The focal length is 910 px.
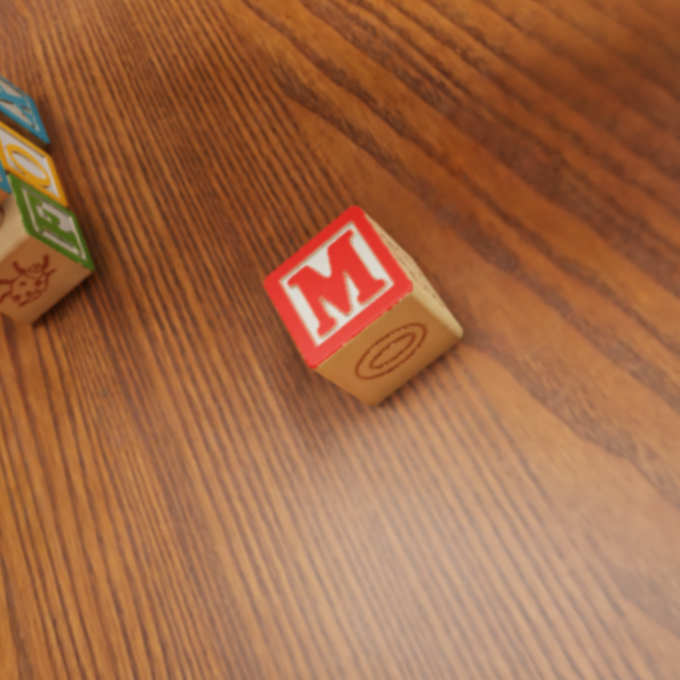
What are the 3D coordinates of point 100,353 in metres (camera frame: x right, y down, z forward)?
(-0.074, 0.004, 0.284)

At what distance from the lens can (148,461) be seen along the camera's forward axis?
25.9cm

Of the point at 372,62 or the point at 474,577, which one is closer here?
the point at 474,577

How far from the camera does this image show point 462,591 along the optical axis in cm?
20.1

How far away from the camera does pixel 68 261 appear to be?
289mm

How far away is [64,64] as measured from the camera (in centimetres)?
35.0

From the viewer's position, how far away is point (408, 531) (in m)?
0.212

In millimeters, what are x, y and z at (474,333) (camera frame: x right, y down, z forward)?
(33, -2, 222)

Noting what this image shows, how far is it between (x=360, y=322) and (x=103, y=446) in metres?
0.106

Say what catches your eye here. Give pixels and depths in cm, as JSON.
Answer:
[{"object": "alphabet block", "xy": [353, 294], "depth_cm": 20.6}]

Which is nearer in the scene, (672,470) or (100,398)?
(672,470)

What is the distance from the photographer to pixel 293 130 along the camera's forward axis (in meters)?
0.277

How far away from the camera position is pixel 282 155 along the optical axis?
0.903 ft

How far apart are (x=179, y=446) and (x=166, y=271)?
0.191 feet

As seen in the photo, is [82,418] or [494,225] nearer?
[494,225]

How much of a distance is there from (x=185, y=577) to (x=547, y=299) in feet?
0.383

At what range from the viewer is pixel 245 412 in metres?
0.248
